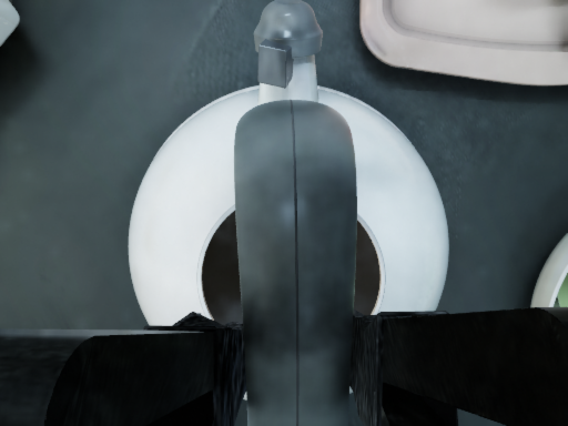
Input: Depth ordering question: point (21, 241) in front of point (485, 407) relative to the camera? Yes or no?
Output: No.
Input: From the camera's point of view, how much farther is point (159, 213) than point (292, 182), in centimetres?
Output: 6.1 cm.
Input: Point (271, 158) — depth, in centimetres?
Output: 9.6 cm.
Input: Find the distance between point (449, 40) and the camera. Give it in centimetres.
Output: 19.9 cm.
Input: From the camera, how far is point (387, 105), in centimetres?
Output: 21.1 cm.
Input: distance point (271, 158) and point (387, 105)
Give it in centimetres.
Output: 12.9 cm.
